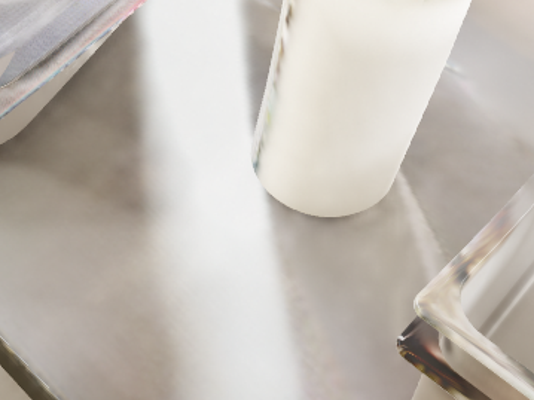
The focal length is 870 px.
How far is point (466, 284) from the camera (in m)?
0.446
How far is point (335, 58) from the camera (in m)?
0.550
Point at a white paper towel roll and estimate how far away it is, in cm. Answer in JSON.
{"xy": [351, 133], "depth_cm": 58.9}
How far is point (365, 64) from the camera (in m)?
0.547
